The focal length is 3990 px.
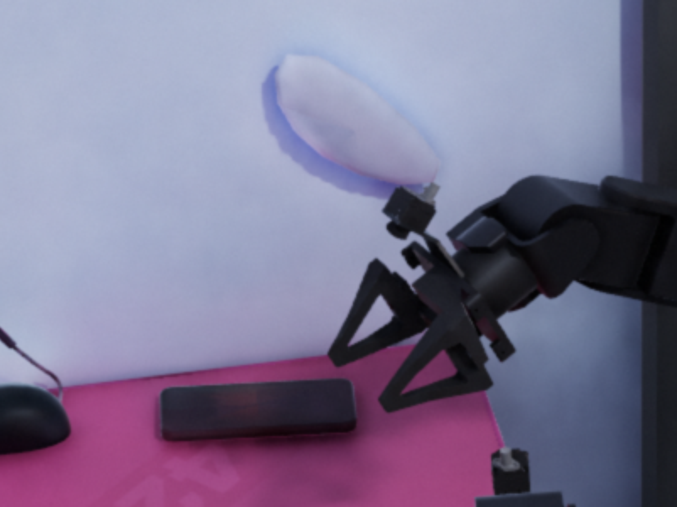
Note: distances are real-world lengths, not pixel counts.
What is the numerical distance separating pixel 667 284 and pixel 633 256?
0.125 feet

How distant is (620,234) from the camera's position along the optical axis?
2895 mm

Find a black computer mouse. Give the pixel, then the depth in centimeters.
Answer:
(44, 418), 310.3 centimeters

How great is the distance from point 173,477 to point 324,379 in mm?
175

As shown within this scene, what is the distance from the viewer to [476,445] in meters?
3.09

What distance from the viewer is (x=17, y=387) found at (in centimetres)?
311.5

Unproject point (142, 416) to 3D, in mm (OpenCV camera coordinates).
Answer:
(-155, 129, 3150)

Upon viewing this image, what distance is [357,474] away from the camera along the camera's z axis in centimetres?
305.9

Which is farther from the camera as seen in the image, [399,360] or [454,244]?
[399,360]

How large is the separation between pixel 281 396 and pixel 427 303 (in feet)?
1.03

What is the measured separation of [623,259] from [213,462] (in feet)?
1.26

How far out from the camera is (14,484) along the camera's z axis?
3.06m

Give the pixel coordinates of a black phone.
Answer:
[335,413]

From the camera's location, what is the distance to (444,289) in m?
2.85

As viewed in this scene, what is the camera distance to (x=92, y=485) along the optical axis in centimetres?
305.5

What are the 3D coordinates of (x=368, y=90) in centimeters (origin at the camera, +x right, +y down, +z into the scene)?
(2.4, -12.7, 310.8)

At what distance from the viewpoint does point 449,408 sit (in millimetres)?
3146
